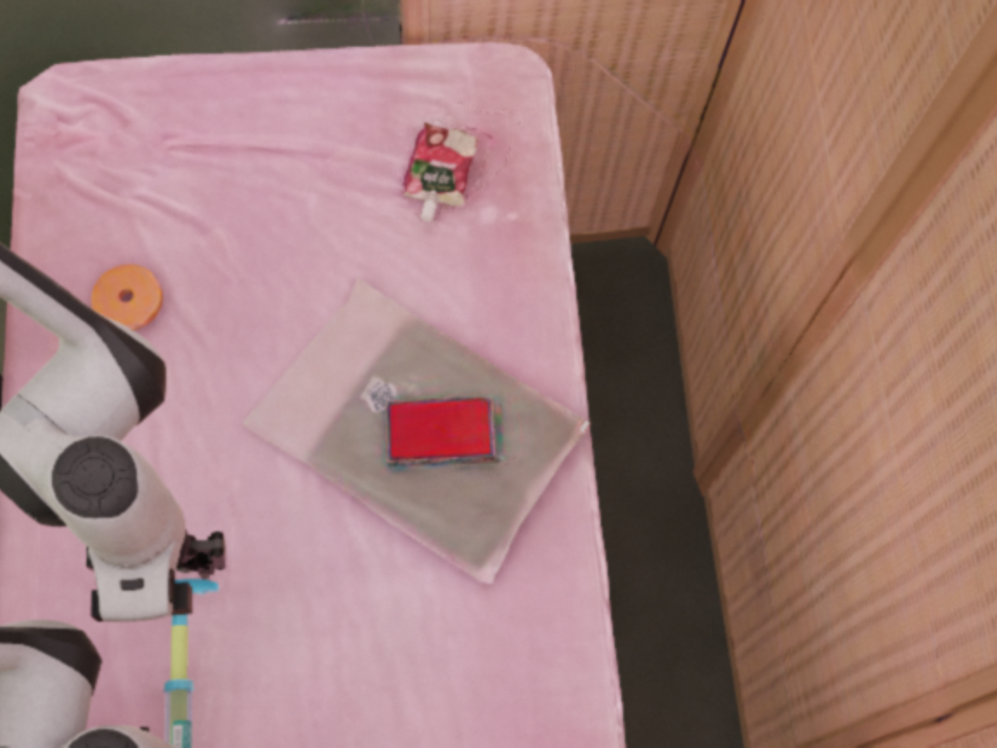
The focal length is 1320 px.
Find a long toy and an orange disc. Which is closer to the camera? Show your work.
Long toy: at (179, 698), depth ≈ 139.4 cm
Orange disc: at (137, 284), depth ≈ 165.4 cm
Comparison: 139.4 < 165.4
Answer: long toy
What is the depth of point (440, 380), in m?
1.612
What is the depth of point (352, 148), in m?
1.748
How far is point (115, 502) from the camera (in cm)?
108.8
